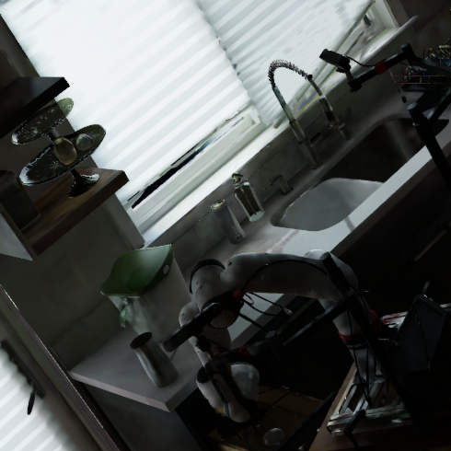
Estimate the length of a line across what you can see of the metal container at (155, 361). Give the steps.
Actual size ≈ 17.6 cm
Edge pixels: (138, 335), (170, 384)
Size in the image = √((170 − 138)² + (384 − 335)²) = 59 px
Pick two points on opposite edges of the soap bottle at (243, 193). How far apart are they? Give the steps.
Actual size ≈ 19.0 cm
Edge pixels: (233, 172), (257, 219)
Size in the image = √((257 − 233)² + (219 − 172)²) = 53 px
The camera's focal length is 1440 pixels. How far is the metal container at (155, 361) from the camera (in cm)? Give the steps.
Distance = focal length × actual size ÷ size in the image = 1440 × 17.6 ÷ 59 = 429.6 cm
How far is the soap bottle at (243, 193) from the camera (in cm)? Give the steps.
Distance = focal length × actual size ÷ size in the image = 1440 × 19.0 ÷ 53 = 516.2 cm
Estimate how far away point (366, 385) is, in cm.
402.5
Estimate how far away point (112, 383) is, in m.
4.58
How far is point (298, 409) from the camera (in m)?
4.51
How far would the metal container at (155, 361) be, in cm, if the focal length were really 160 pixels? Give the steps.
Distance = focal length × actual size ÷ size in the image = 160 × 17.6 ÷ 59 = 47.7 cm
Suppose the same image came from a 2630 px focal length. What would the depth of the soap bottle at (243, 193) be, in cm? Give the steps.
Distance = focal length × actual size ÷ size in the image = 2630 × 19.0 ÷ 53 = 942.8 cm
